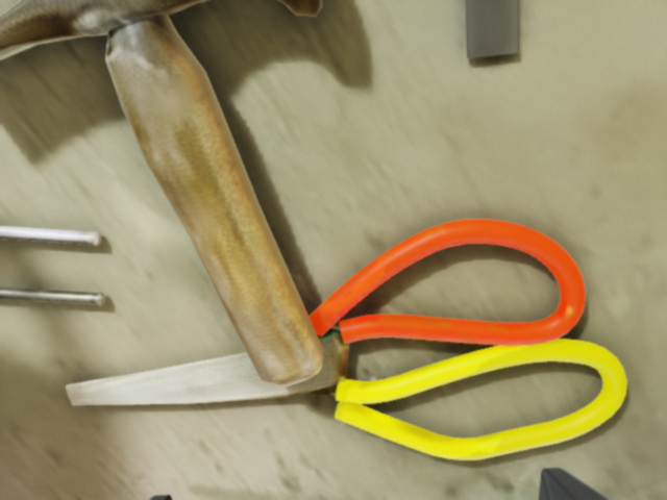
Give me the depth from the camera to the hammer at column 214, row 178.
19.7 cm
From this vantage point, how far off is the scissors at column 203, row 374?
24.9 cm
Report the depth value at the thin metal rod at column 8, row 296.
23.5 cm
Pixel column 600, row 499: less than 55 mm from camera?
no
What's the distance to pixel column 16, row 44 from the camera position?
18.6 cm
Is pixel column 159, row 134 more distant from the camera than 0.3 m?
no
